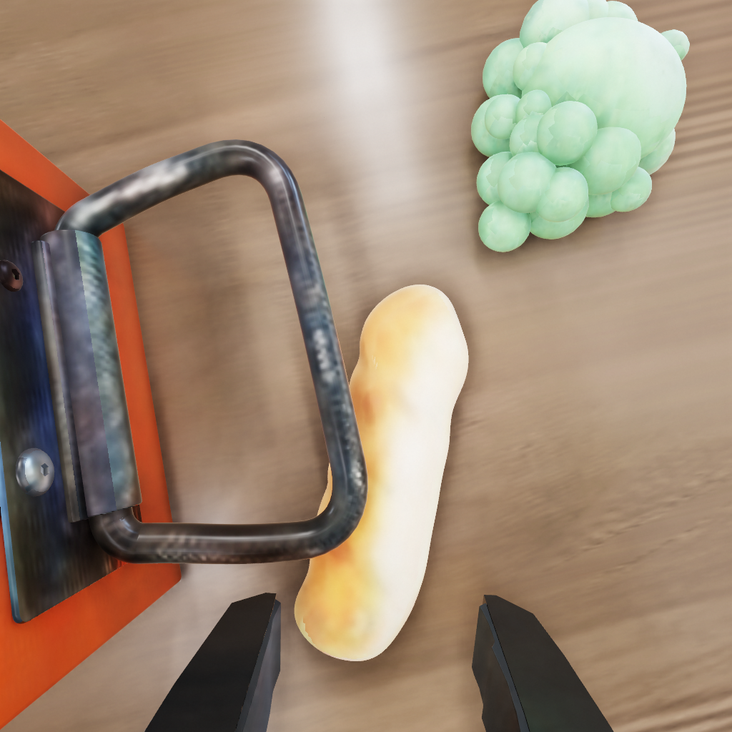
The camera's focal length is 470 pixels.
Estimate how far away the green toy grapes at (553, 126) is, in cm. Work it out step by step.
Real span ≈ 5.7 cm
Edge pixels: (472, 120), (675, 135)
Apparent span = sqrt((675 - 472)^2 + (135 - 120)^2) = 204 px
Depth = focal length * real span / apparent span = 470 * 5.7 / 204 = 13.1 cm
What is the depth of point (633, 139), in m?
0.123
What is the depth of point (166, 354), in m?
0.148
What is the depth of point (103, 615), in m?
0.099
